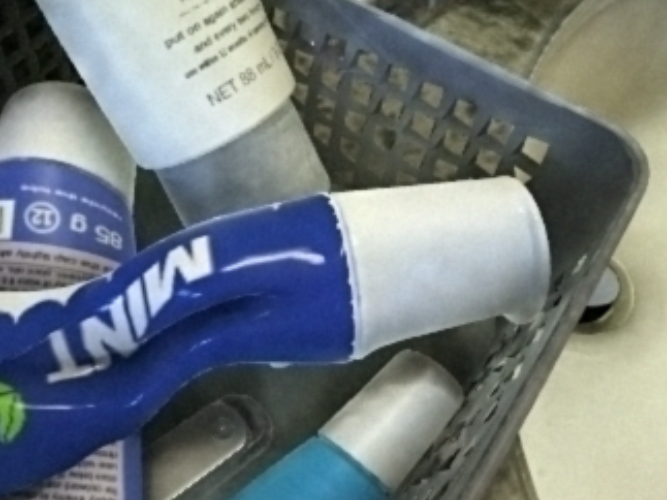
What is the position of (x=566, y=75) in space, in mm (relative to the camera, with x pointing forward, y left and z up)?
(297, -110, 82)

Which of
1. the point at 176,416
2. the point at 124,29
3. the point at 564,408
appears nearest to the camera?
the point at 124,29

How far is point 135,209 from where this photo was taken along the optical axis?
0.570 feet

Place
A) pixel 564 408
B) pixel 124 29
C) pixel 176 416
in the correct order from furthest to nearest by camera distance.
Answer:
pixel 564 408 > pixel 176 416 > pixel 124 29

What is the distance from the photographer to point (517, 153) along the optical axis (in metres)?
0.134

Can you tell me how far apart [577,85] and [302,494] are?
0.269m

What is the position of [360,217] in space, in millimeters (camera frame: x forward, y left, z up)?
(110, -4, 5)

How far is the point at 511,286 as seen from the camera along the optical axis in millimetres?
115

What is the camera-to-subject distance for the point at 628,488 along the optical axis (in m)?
0.271

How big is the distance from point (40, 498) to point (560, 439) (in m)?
0.238

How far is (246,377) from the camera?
0.150 m

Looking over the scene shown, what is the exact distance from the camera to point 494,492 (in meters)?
0.138

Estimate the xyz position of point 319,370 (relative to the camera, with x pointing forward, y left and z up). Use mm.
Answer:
(151, 4, -27)

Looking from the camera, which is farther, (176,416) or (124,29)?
(176,416)

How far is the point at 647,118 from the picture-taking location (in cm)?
37.9

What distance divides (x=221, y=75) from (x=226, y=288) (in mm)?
48

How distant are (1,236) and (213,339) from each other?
56 mm

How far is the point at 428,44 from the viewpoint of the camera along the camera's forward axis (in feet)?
0.427

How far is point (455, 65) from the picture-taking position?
0.424 ft

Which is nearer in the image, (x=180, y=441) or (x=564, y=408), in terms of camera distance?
(x=180, y=441)

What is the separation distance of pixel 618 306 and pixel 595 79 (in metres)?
0.124

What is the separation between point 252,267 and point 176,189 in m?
0.047

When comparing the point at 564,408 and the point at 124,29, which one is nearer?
the point at 124,29
